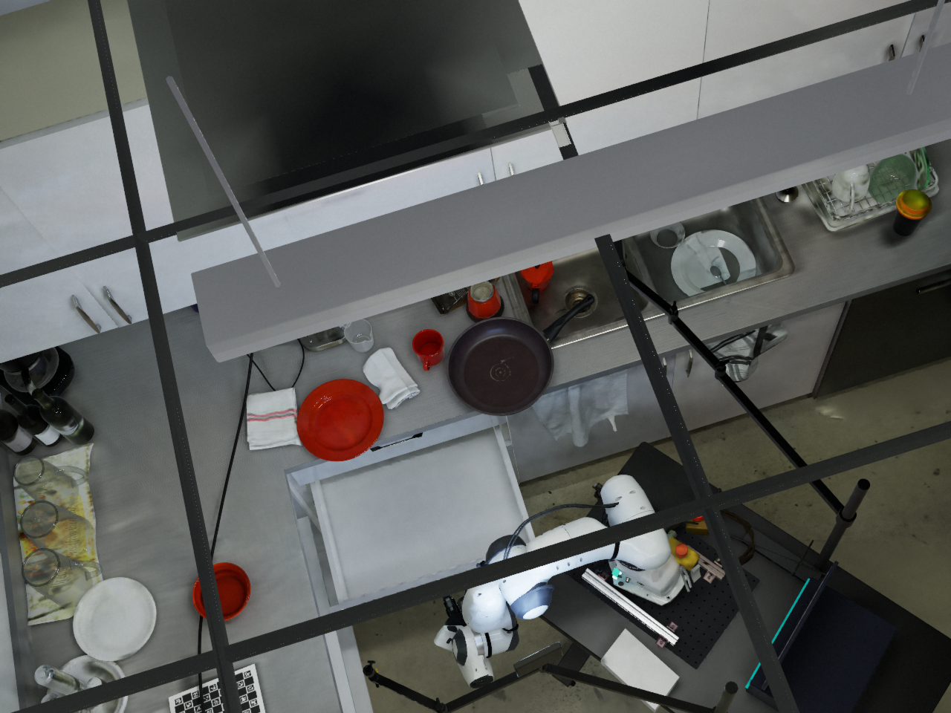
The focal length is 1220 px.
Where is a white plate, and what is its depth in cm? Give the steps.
Pixel: (689, 259)
Endpoints: (671, 270), (748, 247)
Apparent size = sqrt((748 - 671)**2 + (270 - 247)**2) = 80 px
True size ~ 25.6 cm
Depth = focal length * true size / apparent size = 1220 * 25.6 / 80 = 390.4 cm
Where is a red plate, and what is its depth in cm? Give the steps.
Pixel: (328, 432)
Endpoints: (296, 420), (384, 420)
Apparent size = 384 - 296 = 88 px
True size ~ 25.9 cm
Depth = focal length * true size / apparent size = 1220 * 25.9 / 88 = 359.1 cm
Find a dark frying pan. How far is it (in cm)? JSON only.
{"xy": [503, 366], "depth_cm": 360.3}
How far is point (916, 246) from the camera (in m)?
3.636
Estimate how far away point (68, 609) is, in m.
3.429
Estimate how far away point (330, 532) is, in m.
3.799
